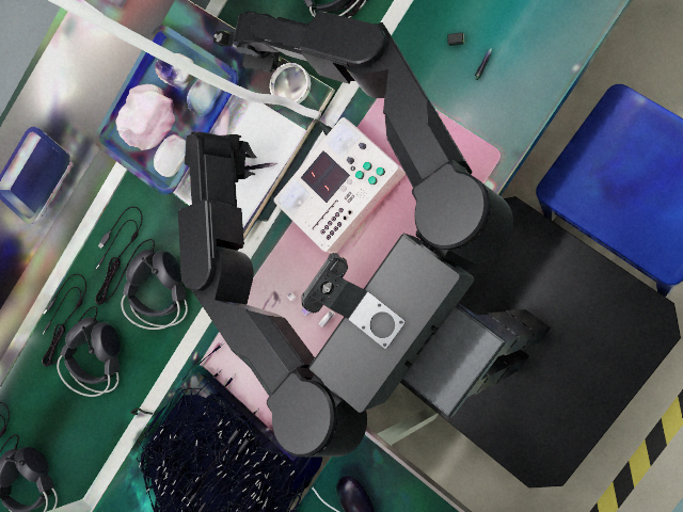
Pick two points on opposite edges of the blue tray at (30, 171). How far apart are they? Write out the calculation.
Real span: about 22.1 cm
Opposite edges: (11, 210), (54, 140)
Span in pixels = sqrt((54 - 11)^2 + (210 - 140)^2) = 82 px
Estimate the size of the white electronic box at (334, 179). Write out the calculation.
Real span: about 24.6 cm
Opposite edges: (296, 224), (371, 139)
Span in pixels = sqrt((371 - 296)^2 + (224 - 139)^2) = 113 px
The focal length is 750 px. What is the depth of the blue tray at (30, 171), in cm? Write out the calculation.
Depth = focal length * real span / span in pixels = 750 * 22.1 / 82 = 202.1 cm
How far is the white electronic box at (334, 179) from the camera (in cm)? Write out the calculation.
Depth = focal length * real span / span in pixels = 750 * 24.6 / 113 = 163.3 cm
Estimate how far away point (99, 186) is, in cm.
192.8
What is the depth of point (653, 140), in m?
1.703
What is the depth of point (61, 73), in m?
1.994
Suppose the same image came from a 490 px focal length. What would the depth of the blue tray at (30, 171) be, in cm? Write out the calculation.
Depth = focal length * real span / span in pixels = 490 * 22.1 / 82 = 132.1 cm
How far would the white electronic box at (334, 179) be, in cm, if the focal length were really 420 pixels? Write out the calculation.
Depth = focal length * real span / span in pixels = 420 * 24.6 / 113 = 91.4 cm
